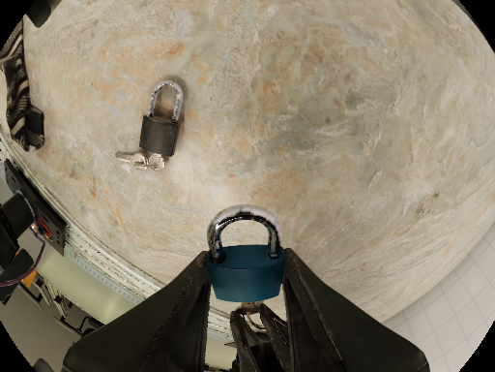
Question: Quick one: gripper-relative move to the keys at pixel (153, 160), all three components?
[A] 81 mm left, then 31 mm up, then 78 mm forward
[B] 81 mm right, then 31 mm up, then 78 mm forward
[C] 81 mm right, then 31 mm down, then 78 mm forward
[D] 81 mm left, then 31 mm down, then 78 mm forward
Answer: A

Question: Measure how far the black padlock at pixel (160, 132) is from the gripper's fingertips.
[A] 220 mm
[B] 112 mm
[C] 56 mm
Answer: B

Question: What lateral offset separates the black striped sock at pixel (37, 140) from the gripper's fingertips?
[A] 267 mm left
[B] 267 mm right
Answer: A

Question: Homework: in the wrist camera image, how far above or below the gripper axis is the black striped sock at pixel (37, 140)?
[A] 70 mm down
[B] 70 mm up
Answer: B

